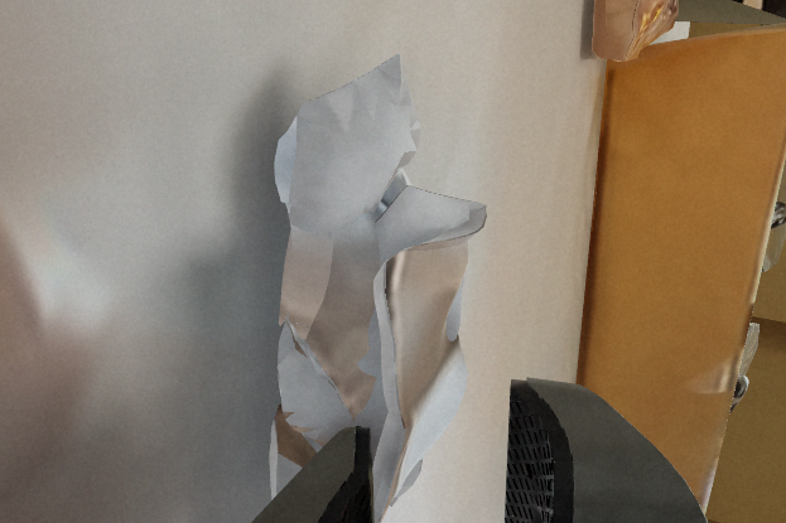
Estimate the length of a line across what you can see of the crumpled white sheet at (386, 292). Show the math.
Physical size ≈ 3.6 cm
Edge pixels: (281, 291), (461, 294)
Apparent size = √((461 − 281)² + (294 − 291)²) = 180 px
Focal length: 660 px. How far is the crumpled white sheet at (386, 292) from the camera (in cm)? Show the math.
Distance from the camera = focal length × physical size / apparent size = 660 × 3.6 / 180 = 13.2 cm
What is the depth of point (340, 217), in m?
0.124
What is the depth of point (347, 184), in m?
0.121
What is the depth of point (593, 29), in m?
0.351
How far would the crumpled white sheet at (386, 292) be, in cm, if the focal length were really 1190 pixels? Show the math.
Distance from the camera = focal length × physical size / apparent size = 1190 × 3.6 / 180 = 23.8 cm
